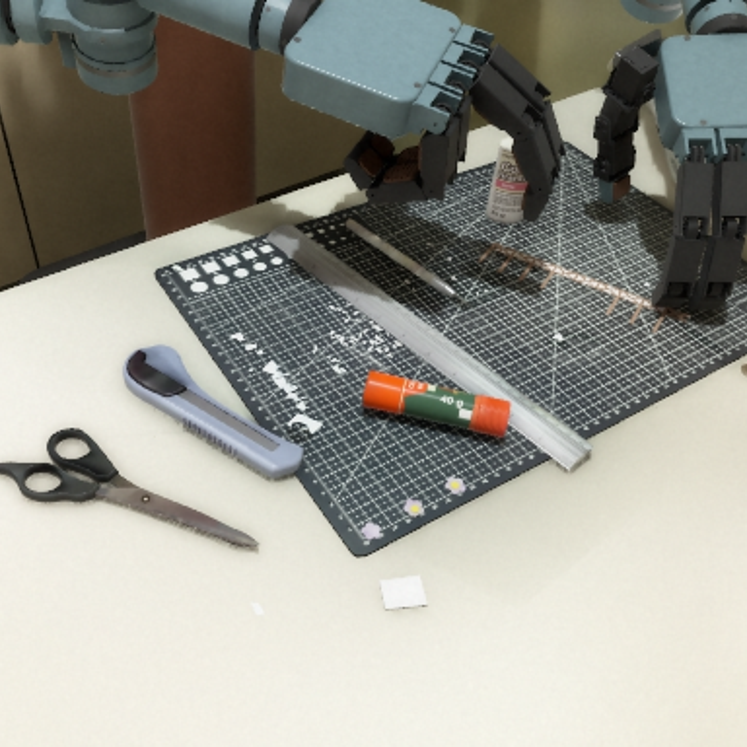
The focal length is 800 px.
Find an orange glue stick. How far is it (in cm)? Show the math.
Position in the image: (463, 413)
Endpoints: (400, 395), (507, 419)
Size in the image = √((507 - 400)² + (419 - 395)²) = 110 px
Real size ≈ 7.0 cm
Distance from the camera = focal length × real size / size in the image = 800 × 7.0 / 110 = 50.9 cm
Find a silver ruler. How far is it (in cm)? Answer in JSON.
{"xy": [535, 428], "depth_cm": 53.5}
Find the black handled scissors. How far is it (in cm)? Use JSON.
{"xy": [107, 471], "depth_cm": 49.2}
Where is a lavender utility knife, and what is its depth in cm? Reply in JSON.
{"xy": [244, 440], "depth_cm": 50.9}
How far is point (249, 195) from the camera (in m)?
1.06
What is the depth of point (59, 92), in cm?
138.5
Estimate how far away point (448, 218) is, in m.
0.71
